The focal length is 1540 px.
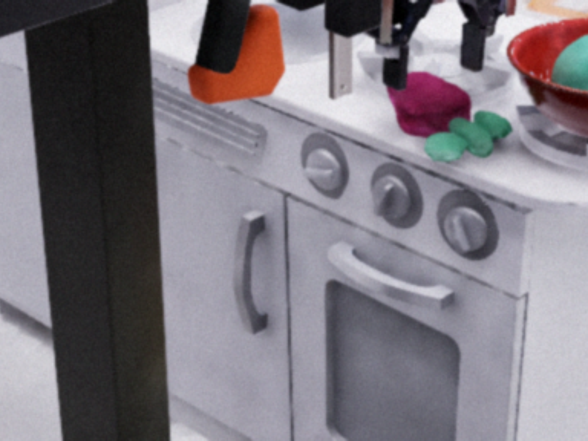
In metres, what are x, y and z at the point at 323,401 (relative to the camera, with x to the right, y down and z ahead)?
(0.028, 0.167, 1.415)

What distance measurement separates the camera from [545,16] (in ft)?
8.728

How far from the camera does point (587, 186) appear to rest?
1.156 metres

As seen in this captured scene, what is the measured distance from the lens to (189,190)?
1.445m

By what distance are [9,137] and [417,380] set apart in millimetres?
562

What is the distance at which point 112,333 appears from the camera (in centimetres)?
111.3

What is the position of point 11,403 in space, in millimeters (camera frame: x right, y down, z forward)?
(-305, 197, 1654)

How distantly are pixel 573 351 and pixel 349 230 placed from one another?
0.214 meters

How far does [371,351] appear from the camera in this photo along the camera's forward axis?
1354mm

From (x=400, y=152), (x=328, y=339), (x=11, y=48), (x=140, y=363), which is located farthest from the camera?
(x=11, y=48)

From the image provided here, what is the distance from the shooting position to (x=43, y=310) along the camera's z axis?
1.714 metres

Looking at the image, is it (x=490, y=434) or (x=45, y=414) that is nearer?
(x=490, y=434)

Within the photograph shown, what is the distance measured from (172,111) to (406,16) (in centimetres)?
32.4

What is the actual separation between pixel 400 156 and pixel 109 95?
28.7 centimetres

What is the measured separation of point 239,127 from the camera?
1.354 m

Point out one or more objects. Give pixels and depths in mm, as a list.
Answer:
- toy oven knob [458,231]: 1196 mm
- pink beet toy [454,133]: 1197 mm

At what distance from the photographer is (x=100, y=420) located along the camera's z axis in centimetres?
117.0
